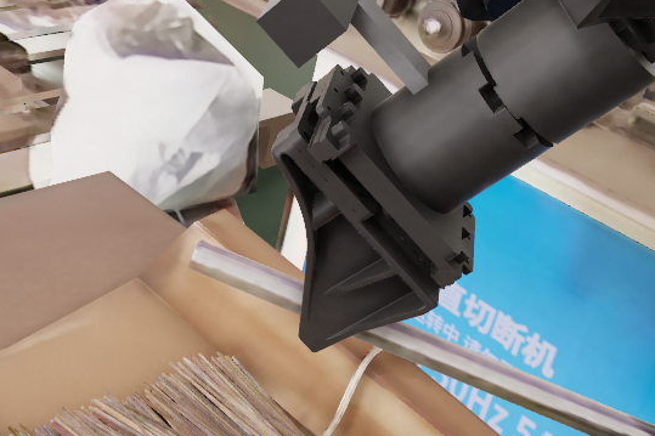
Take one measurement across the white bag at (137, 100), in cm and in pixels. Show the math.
Actual size ≈ 34.0 cm
Endpoints: (59, 96), (259, 107)
Size in the image = √((259 - 59)² + (107 - 96)²) = 200 px
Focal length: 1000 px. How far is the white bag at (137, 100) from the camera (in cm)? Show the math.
Distance = focal length × actual size / size in the image = 1000 × 34.0 / 200 = 170.0 cm
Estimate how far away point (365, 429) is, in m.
0.535
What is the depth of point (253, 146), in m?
1.769
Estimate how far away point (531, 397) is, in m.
0.473
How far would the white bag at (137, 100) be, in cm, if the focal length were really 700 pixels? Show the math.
Distance = focal length × actual size / size in the image = 700 × 34.0 / 200 = 119.0 cm
